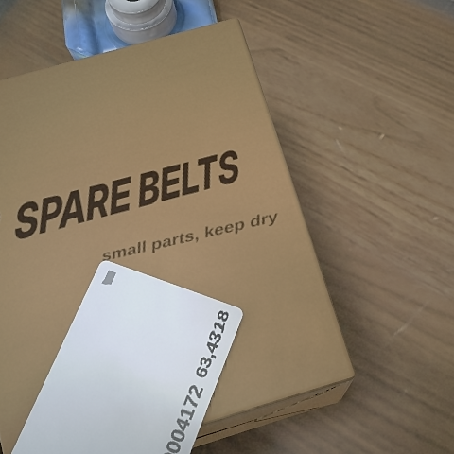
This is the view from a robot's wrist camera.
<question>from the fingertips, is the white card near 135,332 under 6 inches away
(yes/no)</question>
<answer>yes</answer>
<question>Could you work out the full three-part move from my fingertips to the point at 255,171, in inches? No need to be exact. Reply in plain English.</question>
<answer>To get to the point at 255,171: 0 inches left, 0 inches up and 5 inches forward.</answer>
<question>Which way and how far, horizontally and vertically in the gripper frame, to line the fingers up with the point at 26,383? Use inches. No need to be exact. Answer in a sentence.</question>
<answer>Aligning the claw with the point at 26,383 in the gripper frame takes 3 inches left and 2 inches down.</answer>
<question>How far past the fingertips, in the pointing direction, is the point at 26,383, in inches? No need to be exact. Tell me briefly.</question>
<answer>Around 4 inches to go.</answer>
